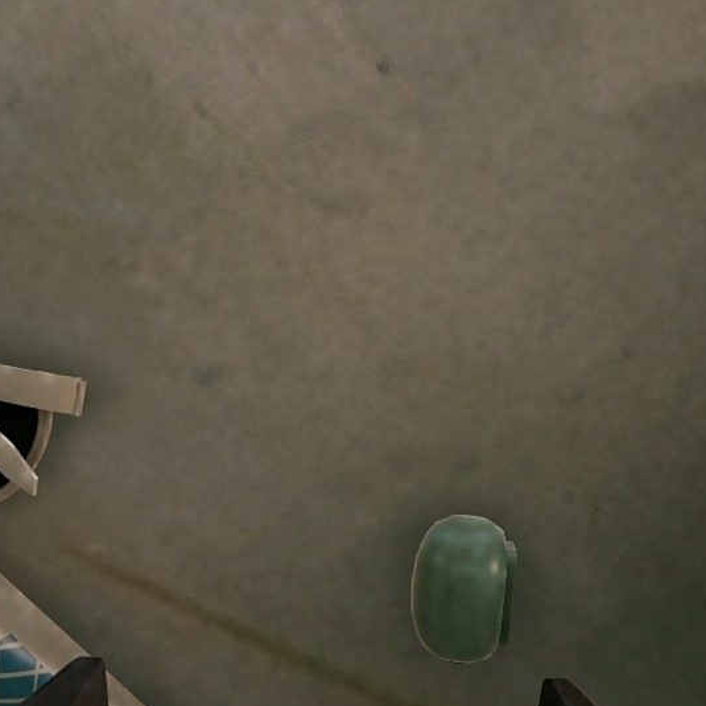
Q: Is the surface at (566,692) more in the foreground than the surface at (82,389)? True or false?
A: true
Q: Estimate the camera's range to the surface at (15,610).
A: In camera coordinates, the surface at (15,610) has a depth of 228 mm.
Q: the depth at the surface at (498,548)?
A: Along the camera's viewing axis, the surface at (498,548) is 226 mm out.
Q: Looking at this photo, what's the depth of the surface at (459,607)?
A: Looking through the camera, the surface at (459,607) is about 223 mm away.
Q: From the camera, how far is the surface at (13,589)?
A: The z-distance from the camera to the surface at (13,589) is 233 mm.
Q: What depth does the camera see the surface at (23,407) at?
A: The z-distance from the camera to the surface at (23,407) is 236 mm.
